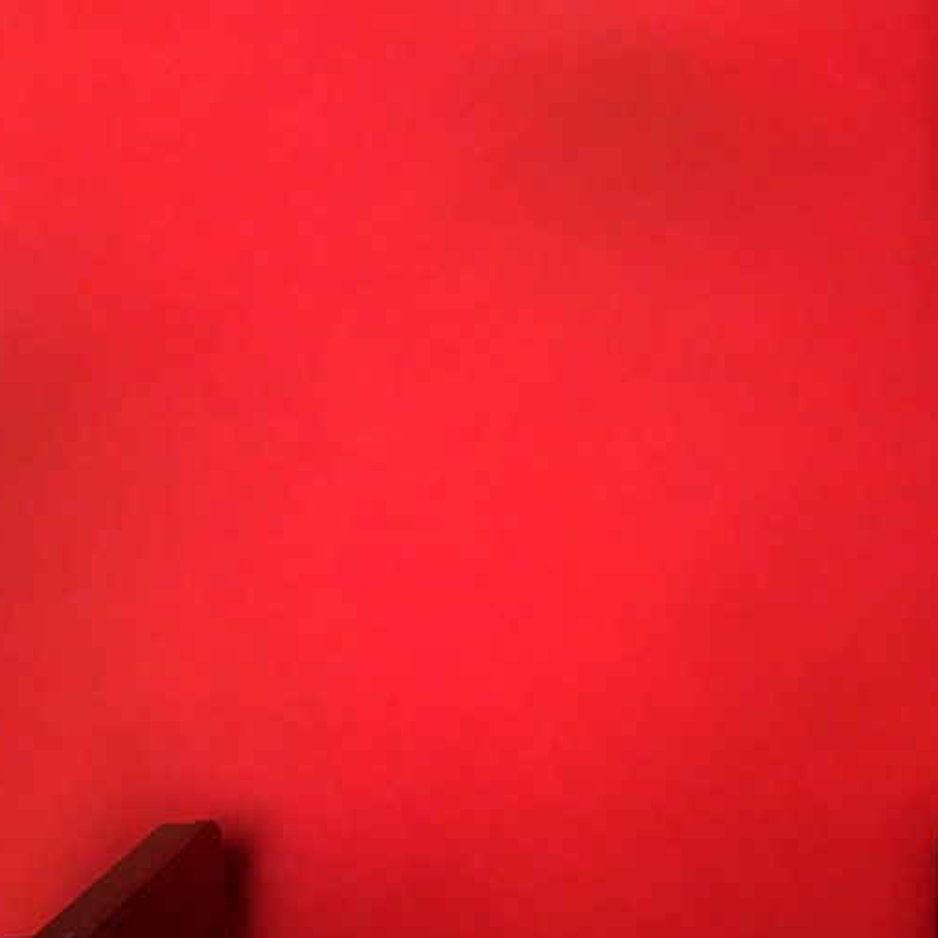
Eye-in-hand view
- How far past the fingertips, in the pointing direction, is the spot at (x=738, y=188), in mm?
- About 22 mm along the axis.
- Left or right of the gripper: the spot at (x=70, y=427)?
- Left, that's it.
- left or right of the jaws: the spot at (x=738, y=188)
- Right, judging by the image.
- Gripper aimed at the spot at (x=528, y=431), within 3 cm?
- no
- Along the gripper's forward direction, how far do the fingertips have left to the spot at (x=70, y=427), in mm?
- Looks like 12 mm.
